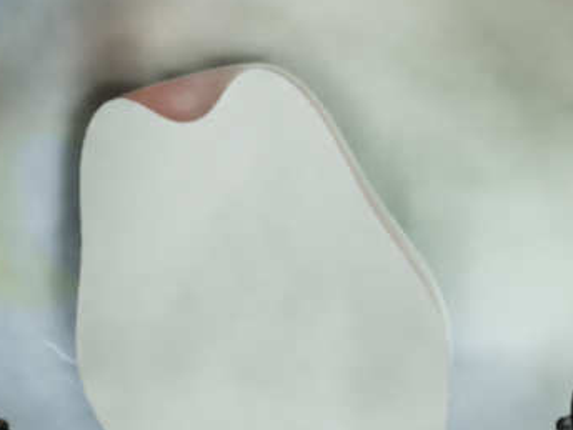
Question: How far off is the spot at pixel (307,212) from whoever took this picture? Use millimeters.
Answer: About 155 mm from the camera.

Question: Report the point-to-point distance between the spot at pixel (222,300) and the spot at pixel (363,427). Use millimeters.
Answer: Best guess: 21 mm.

Question: How far back from the lens is the spot at pixel (535,302)? Use millimeters.
Answer: 183 mm or so.

Question: How far is the spot at pixel (363,427) from where the picture was taken? Use millimeters.
Answer: The camera is 160 mm from the spot at pixel (363,427).

Question: Find the depth of the spot at pixel (503,60). Use millimeters.
Answer: Its depth is about 164 mm.

Question: The spot at pixel (260,157) is how far from the camera? Use millimeters.
Answer: Somewhere near 155 mm.

Question: So how far away from us is the spot at pixel (222,300) in this picture? Use millimeters.
Answer: Looks like 162 mm.

Question: How far does the spot at pixel (538,55) lie from the point of view of this shot? Use millimeters.
Answer: 163 mm or so.

